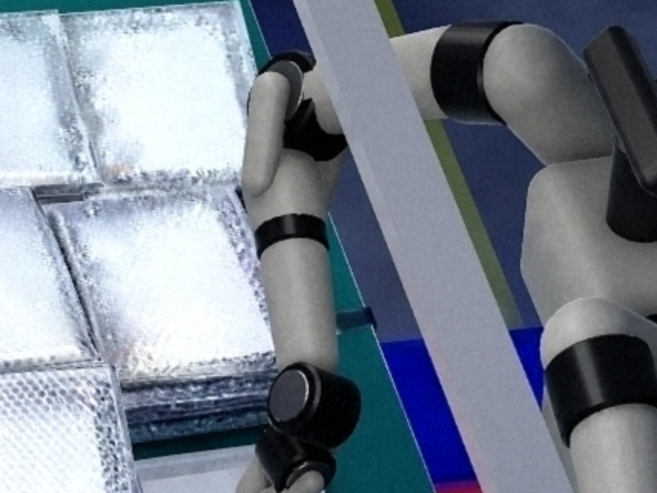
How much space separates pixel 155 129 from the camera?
4638mm

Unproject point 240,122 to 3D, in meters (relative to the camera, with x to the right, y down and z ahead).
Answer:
(-0.087, -0.123, 4.652)

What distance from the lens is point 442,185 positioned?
3.362 metres

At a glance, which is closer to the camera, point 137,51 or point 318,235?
point 318,235

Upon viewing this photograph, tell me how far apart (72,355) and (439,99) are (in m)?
0.548

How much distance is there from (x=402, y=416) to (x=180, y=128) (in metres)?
0.399

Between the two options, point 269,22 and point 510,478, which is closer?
point 510,478

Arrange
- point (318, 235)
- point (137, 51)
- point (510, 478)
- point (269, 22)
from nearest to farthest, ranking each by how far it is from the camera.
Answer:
point (510, 478)
point (318, 235)
point (137, 51)
point (269, 22)

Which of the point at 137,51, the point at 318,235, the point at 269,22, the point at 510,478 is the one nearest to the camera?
the point at 510,478

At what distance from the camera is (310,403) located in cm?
398.3

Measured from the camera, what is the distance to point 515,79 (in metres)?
3.915

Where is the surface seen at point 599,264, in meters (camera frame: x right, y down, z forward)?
(0.221, 0.015, 3.847)

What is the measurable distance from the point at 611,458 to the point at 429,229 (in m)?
0.406

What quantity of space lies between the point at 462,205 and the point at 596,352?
2.130 metres

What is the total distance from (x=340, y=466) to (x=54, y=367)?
0.286m

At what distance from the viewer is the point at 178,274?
4.481 metres

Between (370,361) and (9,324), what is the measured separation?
0.363 metres

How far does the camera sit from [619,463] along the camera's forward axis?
365.6 centimetres

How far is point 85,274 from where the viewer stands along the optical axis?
176.25 inches

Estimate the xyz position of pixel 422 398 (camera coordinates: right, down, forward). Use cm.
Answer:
(10.1, 16.3, 505.8)

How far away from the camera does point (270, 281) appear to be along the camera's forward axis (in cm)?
406.0

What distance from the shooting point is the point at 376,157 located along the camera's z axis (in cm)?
338.0
